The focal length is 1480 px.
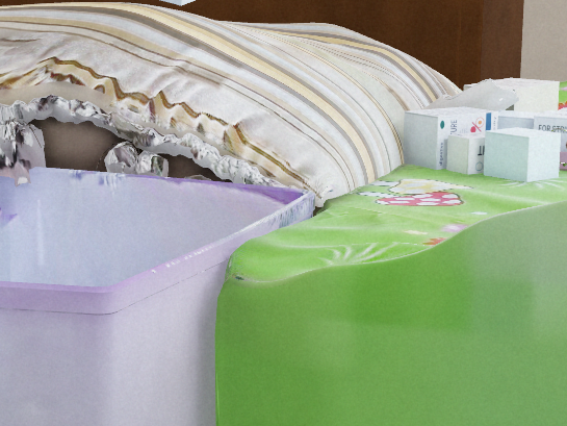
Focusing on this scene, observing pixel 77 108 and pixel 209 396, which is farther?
pixel 77 108

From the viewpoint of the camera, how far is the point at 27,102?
1.03 metres

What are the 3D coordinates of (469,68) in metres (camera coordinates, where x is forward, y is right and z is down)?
(2.874, 0.363, -0.282)

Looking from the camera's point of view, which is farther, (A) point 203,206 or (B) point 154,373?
(A) point 203,206

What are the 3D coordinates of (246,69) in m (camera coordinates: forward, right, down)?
(1.067, -0.027, -0.103)

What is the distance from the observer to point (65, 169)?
1025mm

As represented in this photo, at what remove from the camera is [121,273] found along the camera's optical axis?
102.0cm

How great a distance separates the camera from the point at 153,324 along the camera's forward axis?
0.73 m

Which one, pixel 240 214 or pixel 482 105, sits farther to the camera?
pixel 482 105

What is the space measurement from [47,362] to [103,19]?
1.445 ft

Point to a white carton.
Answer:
(432,143)

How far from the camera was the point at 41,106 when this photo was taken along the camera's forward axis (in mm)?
1028

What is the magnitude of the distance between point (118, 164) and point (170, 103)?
0.06 meters

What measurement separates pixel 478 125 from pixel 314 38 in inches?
8.68

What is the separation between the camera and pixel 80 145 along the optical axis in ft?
3.41

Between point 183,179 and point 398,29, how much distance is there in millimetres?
1957

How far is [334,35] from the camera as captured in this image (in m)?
1.32

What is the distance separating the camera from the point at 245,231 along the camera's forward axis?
2.736ft
